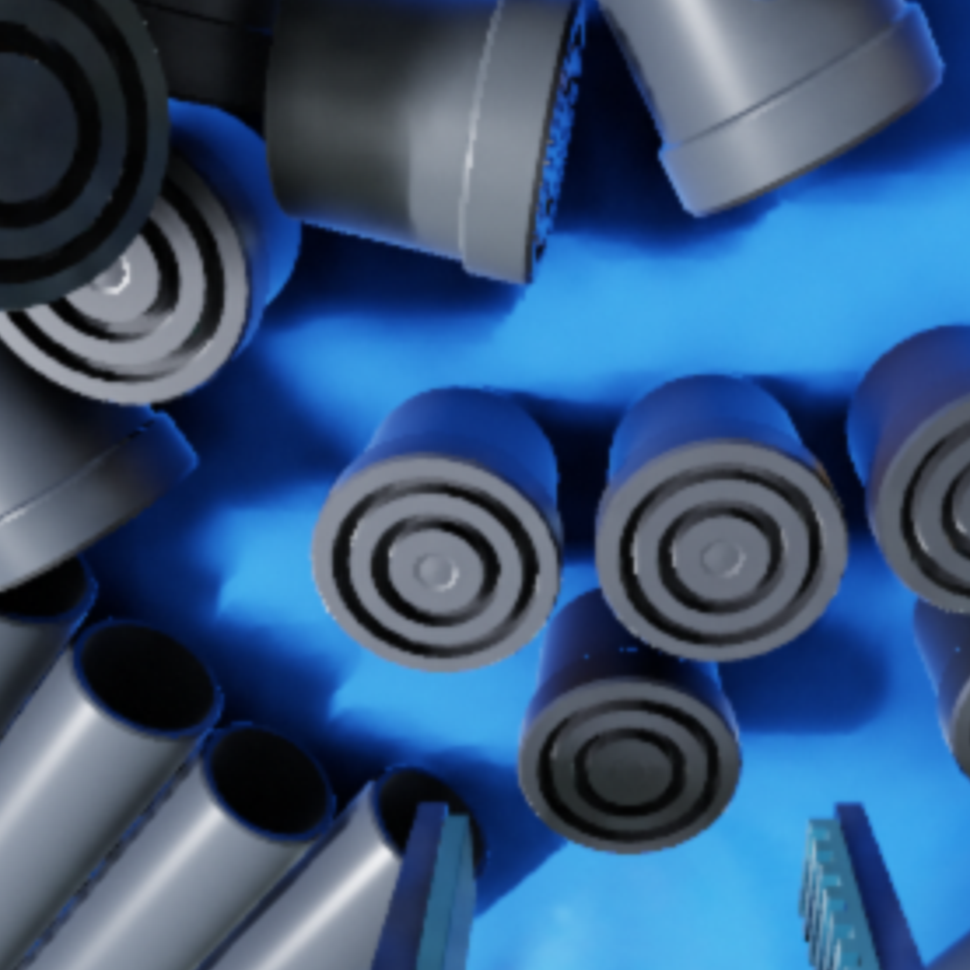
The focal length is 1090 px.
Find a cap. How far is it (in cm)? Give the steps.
Position in the image: (628, 744)
Endpoints: (536, 683), (727, 808)
Size in pixels = sqrt((727 - 536)^2 + (808 - 683)^2) = 228 px
Real size: about 3.4 cm
Depth = focal length * real size / size in pixels = 1090 * 3.4 / 228 = 16.3 cm
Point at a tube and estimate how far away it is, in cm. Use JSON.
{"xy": [40, 852], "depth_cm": 17.3}
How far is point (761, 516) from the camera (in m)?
0.140
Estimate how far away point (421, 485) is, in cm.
13.7
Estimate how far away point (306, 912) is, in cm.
18.4
